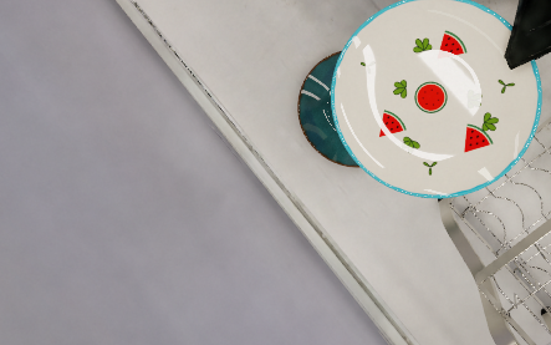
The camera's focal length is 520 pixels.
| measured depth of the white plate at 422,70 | 20.7 inches |
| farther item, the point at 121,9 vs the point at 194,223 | the point at 121,9 |
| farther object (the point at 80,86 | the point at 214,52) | the point at 214,52 |
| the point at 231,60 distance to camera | 39.7 inches |
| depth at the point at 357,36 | 20.8 inches |
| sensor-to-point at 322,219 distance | 40.3 inches |
